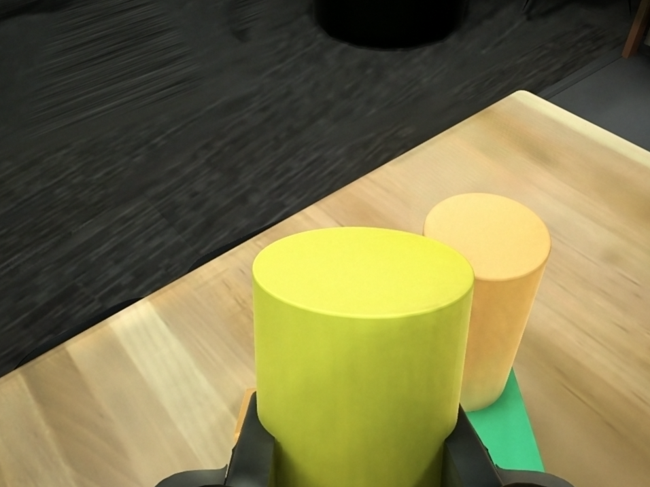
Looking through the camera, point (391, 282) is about 9.6 centimeters away.
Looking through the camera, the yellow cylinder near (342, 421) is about 9.3 centimeters away.
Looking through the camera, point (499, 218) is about 18.7 centimeters away.
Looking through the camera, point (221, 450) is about 29.6 centimeters away.
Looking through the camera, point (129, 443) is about 30.0 centimeters away.
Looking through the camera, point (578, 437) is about 29.6 centimeters away.
